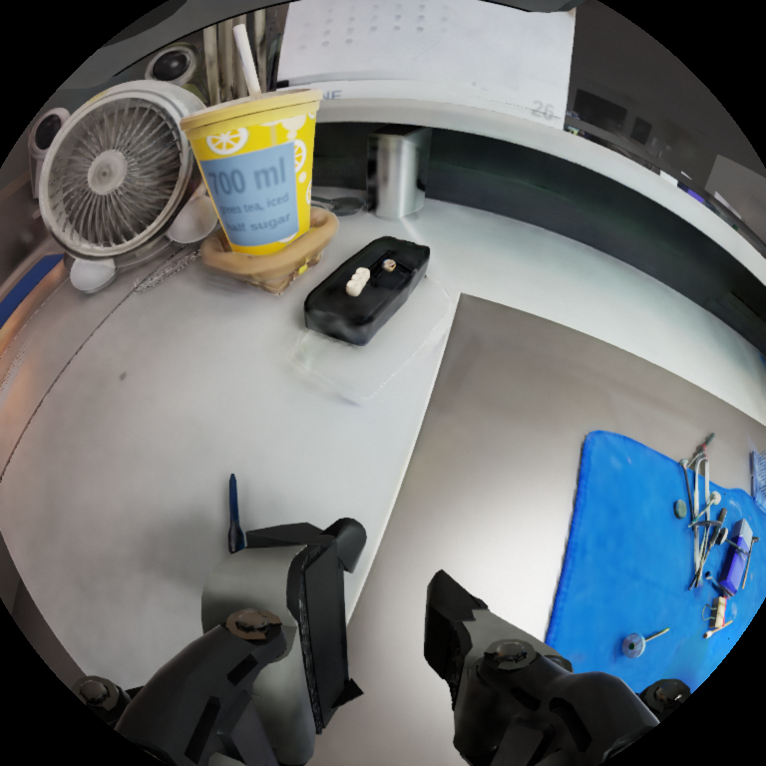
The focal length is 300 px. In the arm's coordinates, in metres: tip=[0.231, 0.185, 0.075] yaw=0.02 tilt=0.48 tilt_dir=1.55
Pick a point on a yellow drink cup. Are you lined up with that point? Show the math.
Yellow drink cup: at (259, 190)
Where the gripper would land: (387, 588)
Error right in the image ≈ -0.083 m
Error up in the image ≈ 0.199 m
Image right, in the arm's axes = (cos(yaw), sin(yaw)) = (cos(0.02), sin(0.02)) = (1.000, 0.020)
Image up, in the arm's axes = (-sin(yaw), cos(yaw)) = (-0.020, 1.000)
Move = error right × image right + error up × image up = -0.083 × (1.000, 0.020) + 0.199 × (-0.020, 1.000) = (-0.087, 0.197) m
Target = tip + move = (0.231, 0.185) + (-0.087, 0.197) = (0.144, 0.382) m
Distance to move = √((-0.087)² + 0.197²) = 0.215 m
Lined up (within 0.02 m)? 0.215 ≥ 0.02, so no
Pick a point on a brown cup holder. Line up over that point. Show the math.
Brown cup holder: at (287, 260)
Where the gripper would land: (387, 588)
Error right in the image ≈ -0.069 m
Error up in the image ≈ 0.189 m
Image right, in the arm's axes = (cos(yaw), sin(yaw)) = (cos(0.02), sin(0.02)) = (1.000, 0.020)
Image up, in the arm's axes = (-sin(yaw), cos(yaw)) = (-0.020, 1.000)
Move = error right × image right + error up × image up = -0.069 × (1.000, 0.020) + 0.189 × (-0.020, 1.000) = (-0.073, 0.188) m
Target = tip + move = (0.231, 0.185) + (-0.073, 0.188) = (0.158, 0.373) m
Distance to move = √((-0.073)² + 0.188²) = 0.202 m
Lined up before moving (within 0.02 m)? 0.202 ≥ 0.02, so no
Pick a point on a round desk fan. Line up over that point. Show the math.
Round desk fan: at (110, 177)
Where the gripper would land: (387, 588)
Error right in the image ≈ -0.281 m
Error up in the image ≈ 0.273 m
Image right, in the arm's axes = (cos(yaw), sin(yaw)) = (cos(0.02), sin(0.02)) = (1.000, 0.020)
Image up, in the arm's axes = (-sin(yaw), cos(yaw)) = (-0.020, 1.000)
Move = error right × image right + error up × image up = -0.281 × (1.000, 0.020) + 0.273 × (-0.020, 1.000) = (-0.286, 0.267) m
Target = tip + move = (0.231, 0.185) + (-0.286, 0.267) = (-0.055, 0.452) m
Distance to move = √((-0.286)² + 0.267²) = 0.391 m
Lined up before moving (within 0.02 m)? 0.391 ≥ 0.02, so no
